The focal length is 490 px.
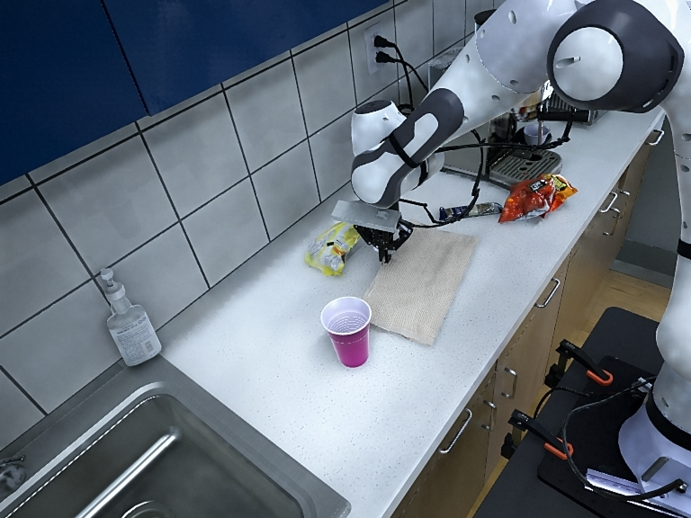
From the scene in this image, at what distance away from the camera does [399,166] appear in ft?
2.404

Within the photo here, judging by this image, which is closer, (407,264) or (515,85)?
(515,85)

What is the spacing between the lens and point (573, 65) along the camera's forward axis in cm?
46.8

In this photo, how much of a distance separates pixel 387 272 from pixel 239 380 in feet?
1.254

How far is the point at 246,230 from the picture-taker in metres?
1.179

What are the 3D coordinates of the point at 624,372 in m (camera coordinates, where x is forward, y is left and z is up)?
(0.913, -0.525, -0.214)

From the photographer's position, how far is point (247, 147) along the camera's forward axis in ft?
3.602

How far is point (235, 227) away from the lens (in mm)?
1147

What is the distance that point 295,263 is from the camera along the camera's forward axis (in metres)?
1.182

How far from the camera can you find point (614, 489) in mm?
733

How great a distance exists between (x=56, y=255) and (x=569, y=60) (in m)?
0.833

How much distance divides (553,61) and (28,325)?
2.954 ft

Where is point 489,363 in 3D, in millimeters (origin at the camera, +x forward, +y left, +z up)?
(908, -270, -196)

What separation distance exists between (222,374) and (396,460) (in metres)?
0.380

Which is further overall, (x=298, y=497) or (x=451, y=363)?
(x=451, y=363)

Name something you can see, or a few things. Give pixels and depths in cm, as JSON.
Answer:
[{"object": "beige towel", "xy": [426, 282], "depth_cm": 105.7}, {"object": "drip tray", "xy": [495, 178], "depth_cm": 129.4}, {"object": "yellow snack wrapper", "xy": [326, 256], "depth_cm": 113.1}, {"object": "plastic cup", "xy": [348, 343], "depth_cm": 85.8}, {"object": "cabinet door", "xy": [592, 252], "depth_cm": 158.8}, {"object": "red snack bag", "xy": [528, 195], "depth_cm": 114.4}]

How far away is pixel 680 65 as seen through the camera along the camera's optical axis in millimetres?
439

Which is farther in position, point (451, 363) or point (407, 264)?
point (407, 264)
